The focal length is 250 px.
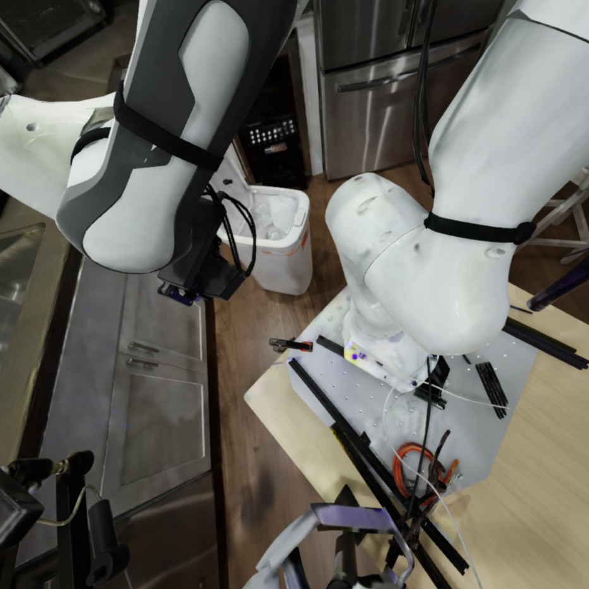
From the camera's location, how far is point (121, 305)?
2.716ft

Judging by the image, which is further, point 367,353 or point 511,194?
point 367,353

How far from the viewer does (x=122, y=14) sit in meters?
1.341

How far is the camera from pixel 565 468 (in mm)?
492

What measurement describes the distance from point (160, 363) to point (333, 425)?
712 millimetres

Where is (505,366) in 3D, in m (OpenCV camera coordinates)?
(0.480, 0.163, 0.568)

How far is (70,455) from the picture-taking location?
382 mm

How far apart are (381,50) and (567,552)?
178.5 cm

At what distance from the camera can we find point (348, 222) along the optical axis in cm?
30.1

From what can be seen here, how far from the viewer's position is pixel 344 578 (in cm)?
32.5

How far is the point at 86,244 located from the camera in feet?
0.656

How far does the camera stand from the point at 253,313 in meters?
1.543

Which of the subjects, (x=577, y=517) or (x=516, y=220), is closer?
(x=516, y=220)

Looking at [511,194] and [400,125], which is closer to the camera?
[511,194]

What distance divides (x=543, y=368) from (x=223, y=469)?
1.321m

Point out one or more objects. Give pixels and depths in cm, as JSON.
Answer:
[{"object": "black step stool", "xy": [283, 167], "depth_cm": 170.5}, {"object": "cabinet door", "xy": [146, 418], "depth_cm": 83.9}]

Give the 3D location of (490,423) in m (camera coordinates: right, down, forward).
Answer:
(0.416, 0.274, 0.531)

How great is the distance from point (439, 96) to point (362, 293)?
66.87 inches
